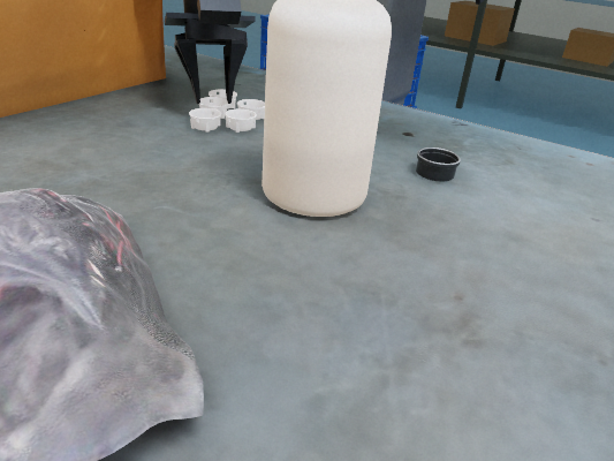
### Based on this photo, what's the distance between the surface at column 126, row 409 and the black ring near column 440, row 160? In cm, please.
44.5 centimetres.

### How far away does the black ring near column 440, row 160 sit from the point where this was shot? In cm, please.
57.4 centimetres.

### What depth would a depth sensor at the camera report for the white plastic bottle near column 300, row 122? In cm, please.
41.1 centimetres.

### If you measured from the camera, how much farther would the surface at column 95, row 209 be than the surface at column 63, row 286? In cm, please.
10.4 centimetres.

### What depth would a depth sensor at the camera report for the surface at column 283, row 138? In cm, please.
42.6 centimetres.

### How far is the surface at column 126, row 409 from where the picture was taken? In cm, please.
23.0 centimetres.

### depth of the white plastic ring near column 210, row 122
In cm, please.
61.4 centimetres.

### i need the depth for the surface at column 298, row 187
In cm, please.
44.0 centimetres.

